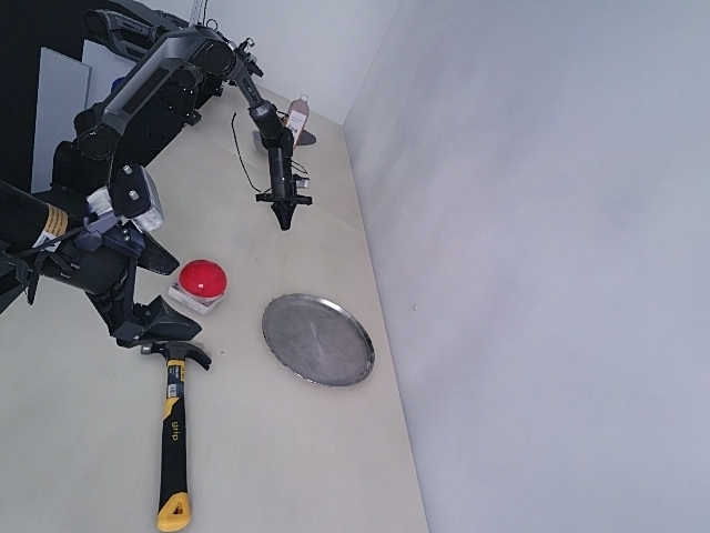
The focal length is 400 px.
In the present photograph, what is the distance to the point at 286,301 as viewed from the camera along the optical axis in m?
0.90

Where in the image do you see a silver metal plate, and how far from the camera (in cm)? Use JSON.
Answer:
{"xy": [296, 329], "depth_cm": 85.2}

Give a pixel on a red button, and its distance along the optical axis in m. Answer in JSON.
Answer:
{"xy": [194, 284], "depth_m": 0.734}

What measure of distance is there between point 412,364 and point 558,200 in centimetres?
42.7

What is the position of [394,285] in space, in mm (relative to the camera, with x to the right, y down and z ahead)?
(103, 51, 1046)

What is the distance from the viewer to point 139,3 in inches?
58.09

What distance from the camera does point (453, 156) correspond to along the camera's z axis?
987 millimetres

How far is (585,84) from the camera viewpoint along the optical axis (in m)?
0.65

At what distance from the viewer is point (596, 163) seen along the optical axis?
1.873 feet

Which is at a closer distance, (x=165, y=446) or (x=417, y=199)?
(x=165, y=446)

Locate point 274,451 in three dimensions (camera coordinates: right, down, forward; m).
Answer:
(-0.124, 0.285, 0.615)

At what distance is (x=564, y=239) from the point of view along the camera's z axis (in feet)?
1.90

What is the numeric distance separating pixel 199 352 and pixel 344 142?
178.0 cm

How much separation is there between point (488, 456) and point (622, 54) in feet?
2.04

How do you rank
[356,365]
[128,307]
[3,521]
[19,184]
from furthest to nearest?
[19,184], [356,365], [3,521], [128,307]

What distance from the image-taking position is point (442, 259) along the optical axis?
34.29 inches

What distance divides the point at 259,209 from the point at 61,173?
0.49 metres

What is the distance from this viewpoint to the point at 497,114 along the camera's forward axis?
86.1cm

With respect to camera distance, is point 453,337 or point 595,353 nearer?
point 595,353
